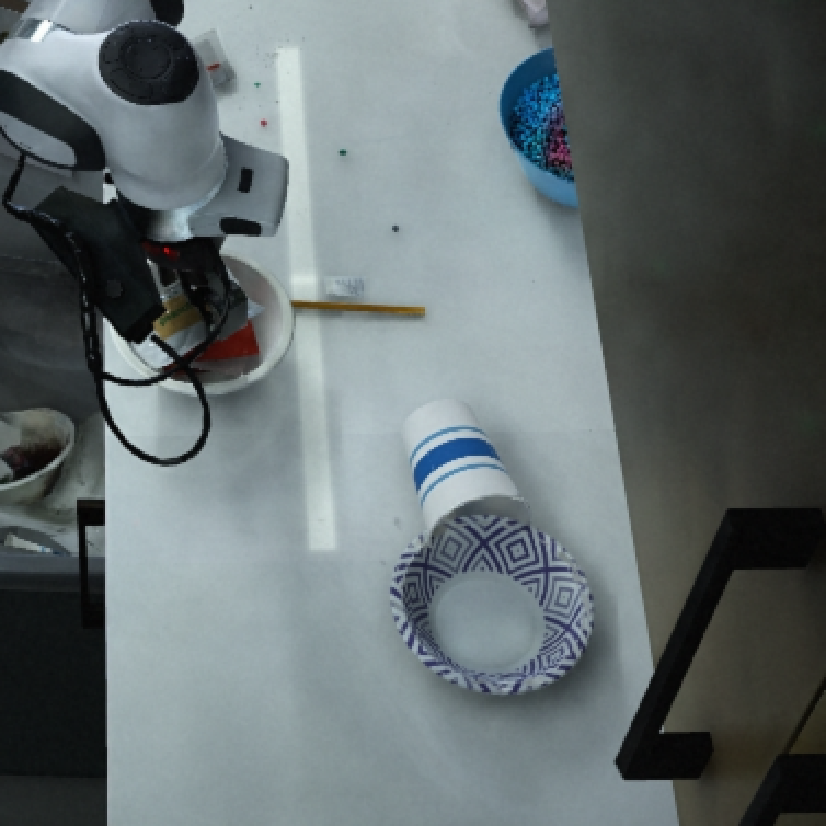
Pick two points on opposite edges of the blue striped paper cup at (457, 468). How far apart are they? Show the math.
Real size ≈ 7.0 cm
Edge pixels: (414, 479), (499, 458)
Size in the image = √((499 − 414)² + (479 − 458)²) = 88 px
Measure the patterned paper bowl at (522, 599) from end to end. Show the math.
Real size ≈ 16.2 cm
Edge pixels: (390, 604), (593, 604)
Size in the image = 593 − 390 = 203 px
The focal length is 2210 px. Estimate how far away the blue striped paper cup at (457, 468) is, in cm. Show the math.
Depth = focal length × real size ÷ size in the image = 2210 × 7.0 ÷ 88 = 175.8 cm
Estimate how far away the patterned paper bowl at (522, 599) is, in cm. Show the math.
Depth = focal length × real size ÷ size in the image = 2210 × 16.2 ÷ 203 = 176.4 cm
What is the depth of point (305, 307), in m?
1.944
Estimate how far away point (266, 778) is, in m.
1.692
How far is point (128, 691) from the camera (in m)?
1.728
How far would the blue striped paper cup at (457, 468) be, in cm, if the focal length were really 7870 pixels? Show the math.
Depth = focal length × real size ÷ size in the image = 7870 × 7.0 ÷ 88 = 626.0 cm
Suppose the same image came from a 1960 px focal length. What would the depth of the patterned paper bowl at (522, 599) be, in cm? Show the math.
Depth = focal length × real size ÷ size in the image = 1960 × 16.2 ÷ 203 = 156.4 cm
